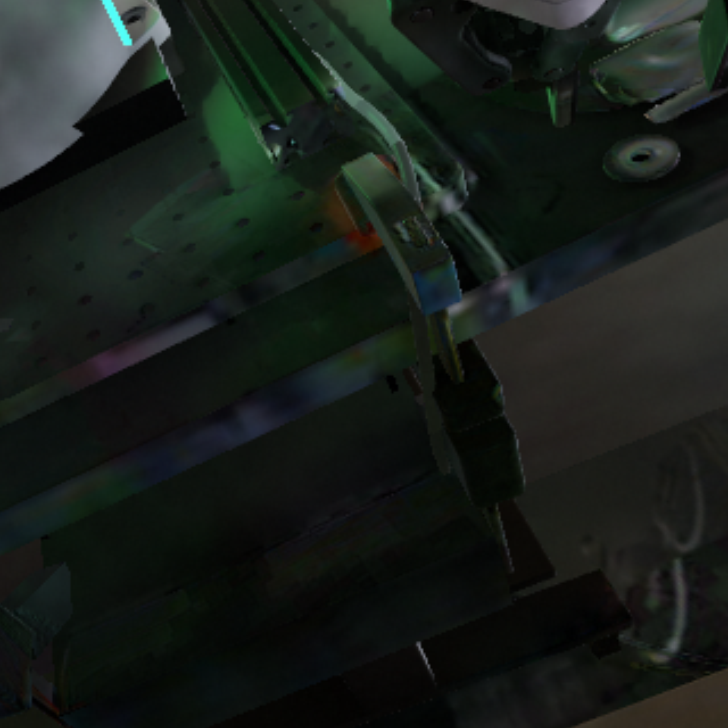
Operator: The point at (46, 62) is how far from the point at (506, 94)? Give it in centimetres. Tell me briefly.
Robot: Around 20.0 centimetres, point to point.
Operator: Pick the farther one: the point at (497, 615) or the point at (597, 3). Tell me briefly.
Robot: The point at (497, 615) is the more distant one.
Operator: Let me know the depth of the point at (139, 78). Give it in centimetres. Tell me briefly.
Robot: It's 39.0 centimetres away.
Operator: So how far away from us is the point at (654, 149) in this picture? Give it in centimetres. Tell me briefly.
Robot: Estimated at 35.2 centimetres.
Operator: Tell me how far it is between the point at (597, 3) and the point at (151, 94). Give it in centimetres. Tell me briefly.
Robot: They're about 28.9 centimetres apart.
